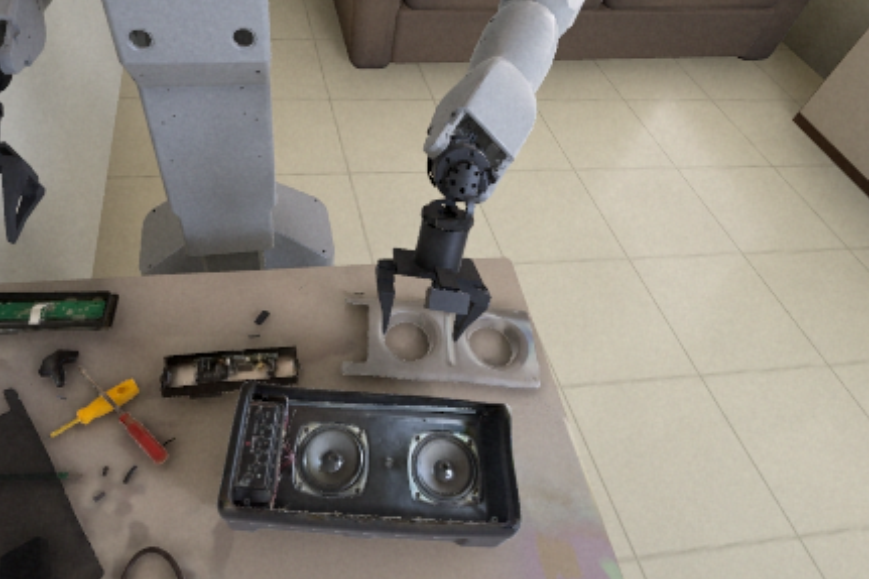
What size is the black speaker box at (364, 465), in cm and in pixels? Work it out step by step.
Physical span ≈ 29.9 cm
Opposite edges: (226, 454), (516, 478)
Span in the image = √((516 − 226)² + (478 − 454)²) = 291 px
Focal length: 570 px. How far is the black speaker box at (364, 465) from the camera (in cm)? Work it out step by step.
Depth = focal length × physical span ÷ span in the image = 570 × 29.9 ÷ 291 = 58.6 cm
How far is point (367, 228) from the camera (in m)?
2.005
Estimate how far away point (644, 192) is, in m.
2.273
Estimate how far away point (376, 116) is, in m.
2.411
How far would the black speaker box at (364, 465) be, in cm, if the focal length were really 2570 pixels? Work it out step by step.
Depth = focal length × physical span ÷ span in the image = 2570 × 29.9 ÷ 291 = 264.1 cm
